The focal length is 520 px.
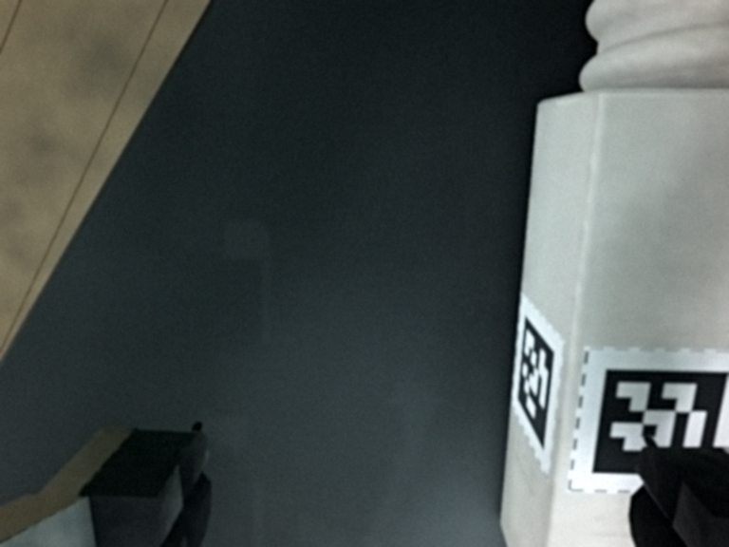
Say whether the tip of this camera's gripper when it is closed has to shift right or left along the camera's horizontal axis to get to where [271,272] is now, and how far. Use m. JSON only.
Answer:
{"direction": "left", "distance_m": 0.029}

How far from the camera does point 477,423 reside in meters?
0.124

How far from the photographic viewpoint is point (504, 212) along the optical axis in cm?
11.1

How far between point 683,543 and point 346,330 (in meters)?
0.072

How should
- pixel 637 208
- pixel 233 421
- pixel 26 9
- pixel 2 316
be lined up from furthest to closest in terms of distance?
pixel 2 316 > pixel 26 9 > pixel 233 421 > pixel 637 208

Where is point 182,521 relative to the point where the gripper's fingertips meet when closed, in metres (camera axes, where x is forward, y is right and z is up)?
(-0.007, -0.034, -0.004)

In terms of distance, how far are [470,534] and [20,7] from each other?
0.977 metres

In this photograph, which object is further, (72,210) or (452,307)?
(72,210)

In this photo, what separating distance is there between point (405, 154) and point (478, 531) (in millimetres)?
95

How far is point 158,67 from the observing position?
2.641 ft

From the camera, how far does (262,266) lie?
116 millimetres

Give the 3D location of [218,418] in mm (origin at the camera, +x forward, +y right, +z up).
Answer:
(126, -35, -35)

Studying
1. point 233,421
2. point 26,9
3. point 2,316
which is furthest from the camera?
point 2,316

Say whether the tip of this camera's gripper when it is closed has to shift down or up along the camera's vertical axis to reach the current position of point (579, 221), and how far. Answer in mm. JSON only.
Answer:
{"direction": "up", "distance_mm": 39}

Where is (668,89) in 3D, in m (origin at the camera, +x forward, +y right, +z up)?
(0.074, 0.043, 0.026)

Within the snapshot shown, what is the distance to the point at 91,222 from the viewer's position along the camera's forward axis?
115 mm

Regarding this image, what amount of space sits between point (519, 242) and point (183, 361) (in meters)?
0.081

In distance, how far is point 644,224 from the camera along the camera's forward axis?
0.078 m

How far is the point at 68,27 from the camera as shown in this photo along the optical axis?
79.5 centimetres

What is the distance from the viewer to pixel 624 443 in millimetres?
88

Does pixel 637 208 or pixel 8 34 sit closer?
pixel 637 208

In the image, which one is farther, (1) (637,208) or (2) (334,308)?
(2) (334,308)

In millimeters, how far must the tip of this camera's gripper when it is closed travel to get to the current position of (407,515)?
59

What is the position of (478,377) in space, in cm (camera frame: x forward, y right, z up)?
(12.1, 2.7, -2.4)

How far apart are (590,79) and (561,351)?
0.150ft

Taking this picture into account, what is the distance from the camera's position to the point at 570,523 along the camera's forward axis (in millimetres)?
93

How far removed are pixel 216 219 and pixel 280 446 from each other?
0.057 meters
